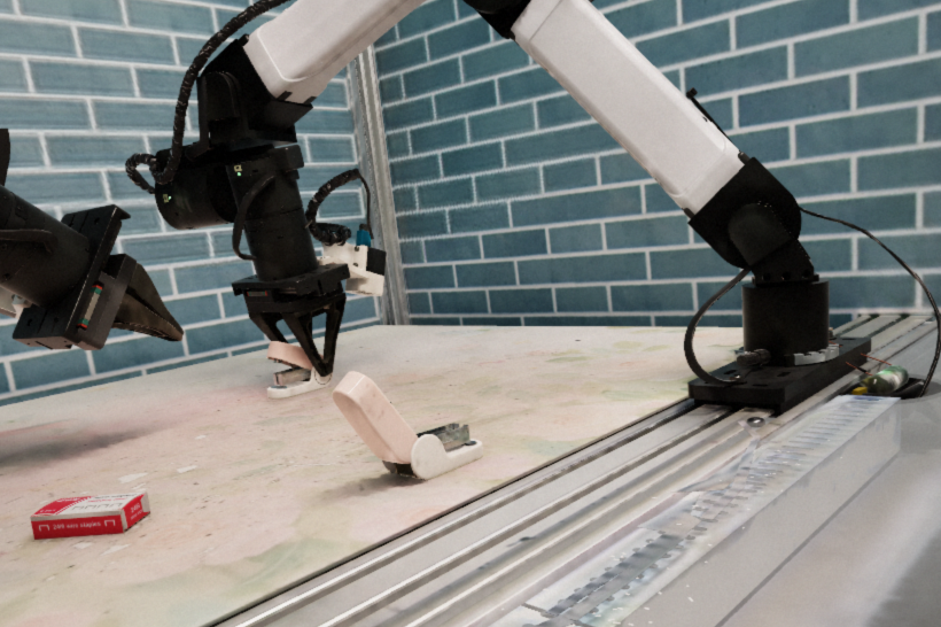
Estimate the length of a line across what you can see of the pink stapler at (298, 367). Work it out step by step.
True span ≈ 4.5 cm
Edges: (298, 346), (300, 394)
Span in the image = √((300 - 298)² + (394 - 346)²) = 48 px
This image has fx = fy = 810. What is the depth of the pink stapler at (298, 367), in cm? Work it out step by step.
Depth = focal length × true span / span in the image = 810 × 4.5 / 48 = 75.9 cm
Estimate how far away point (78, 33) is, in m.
0.951
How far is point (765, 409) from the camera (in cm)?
54.4
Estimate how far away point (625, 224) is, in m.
1.029
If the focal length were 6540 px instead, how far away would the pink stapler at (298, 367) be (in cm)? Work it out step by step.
Depth = focal length × true span / span in the image = 6540 × 4.5 / 48 = 613.1 cm
